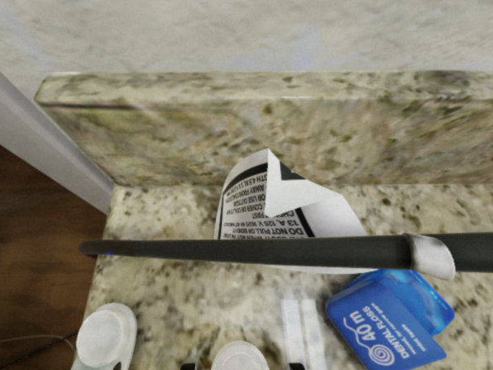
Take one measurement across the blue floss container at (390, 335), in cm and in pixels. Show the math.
Actual span ≈ 5.6 cm
Opposite edges: (354, 352), (436, 291)
Span in the image = sqrt((436 - 354)^2 + (352 - 291)^2) = 102 px
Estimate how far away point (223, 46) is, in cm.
8.1
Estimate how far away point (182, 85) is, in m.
0.09
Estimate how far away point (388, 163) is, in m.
0.13
